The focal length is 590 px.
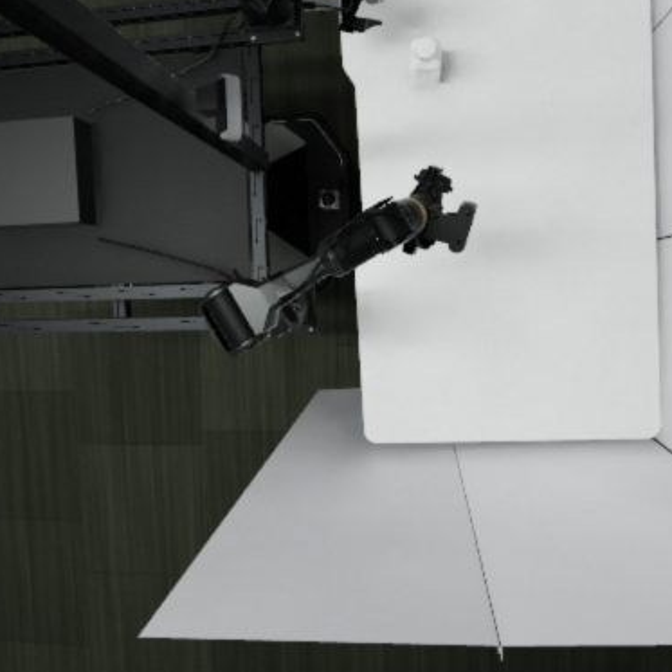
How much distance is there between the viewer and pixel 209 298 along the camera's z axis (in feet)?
2.717

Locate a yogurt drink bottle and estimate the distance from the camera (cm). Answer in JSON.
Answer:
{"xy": [427, 71], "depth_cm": 112.5}

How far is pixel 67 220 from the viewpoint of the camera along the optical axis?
50.27 inches

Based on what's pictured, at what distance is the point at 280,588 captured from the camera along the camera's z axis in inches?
30.63

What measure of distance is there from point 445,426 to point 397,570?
0.507 meters

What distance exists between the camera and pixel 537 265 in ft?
3.976

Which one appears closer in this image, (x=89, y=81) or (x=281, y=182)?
(x=89, y=81)

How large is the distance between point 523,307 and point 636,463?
360mm

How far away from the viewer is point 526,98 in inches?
46.58

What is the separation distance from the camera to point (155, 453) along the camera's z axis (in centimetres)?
217.9

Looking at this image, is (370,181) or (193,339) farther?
(193,339)

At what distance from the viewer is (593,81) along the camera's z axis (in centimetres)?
116.3

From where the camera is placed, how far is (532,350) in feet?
4.036

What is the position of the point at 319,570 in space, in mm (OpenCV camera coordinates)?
(-23, 320, 817)

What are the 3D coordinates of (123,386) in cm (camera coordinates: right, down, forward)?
(-78.5, 18.6, 217.2)

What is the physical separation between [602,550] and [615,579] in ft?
0.245

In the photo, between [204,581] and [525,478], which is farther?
[525,478]

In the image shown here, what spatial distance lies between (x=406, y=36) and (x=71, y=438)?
6.000 feet
